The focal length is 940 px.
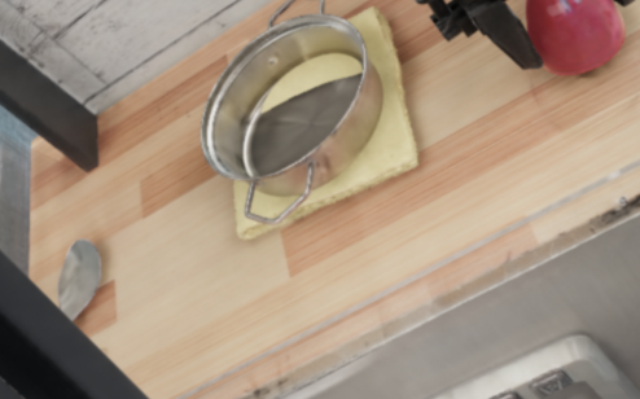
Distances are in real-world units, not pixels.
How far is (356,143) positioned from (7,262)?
34.6 centimetres

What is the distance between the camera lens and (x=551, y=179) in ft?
1.338

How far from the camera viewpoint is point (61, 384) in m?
0.129

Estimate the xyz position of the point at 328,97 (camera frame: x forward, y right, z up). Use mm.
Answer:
(498, 4, 54)

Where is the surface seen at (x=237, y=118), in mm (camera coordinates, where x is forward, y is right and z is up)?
(516, -45, 44)

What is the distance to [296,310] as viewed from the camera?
0.449m

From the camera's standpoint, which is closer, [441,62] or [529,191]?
[529,191]

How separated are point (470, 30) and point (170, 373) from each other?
224 millimetres

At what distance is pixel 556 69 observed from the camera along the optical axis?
424 millimetres

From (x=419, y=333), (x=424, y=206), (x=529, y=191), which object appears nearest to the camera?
(x=529, y=191)

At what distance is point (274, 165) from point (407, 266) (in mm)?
105

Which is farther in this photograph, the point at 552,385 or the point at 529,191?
the point at 552,385

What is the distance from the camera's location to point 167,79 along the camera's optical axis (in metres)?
0.603

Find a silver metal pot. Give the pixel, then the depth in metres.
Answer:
(315, 121), 0.494 metres

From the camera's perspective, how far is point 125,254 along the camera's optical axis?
0.539 metres

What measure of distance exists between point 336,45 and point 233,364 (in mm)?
177

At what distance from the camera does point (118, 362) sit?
0.498m

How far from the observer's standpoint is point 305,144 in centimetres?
49.0
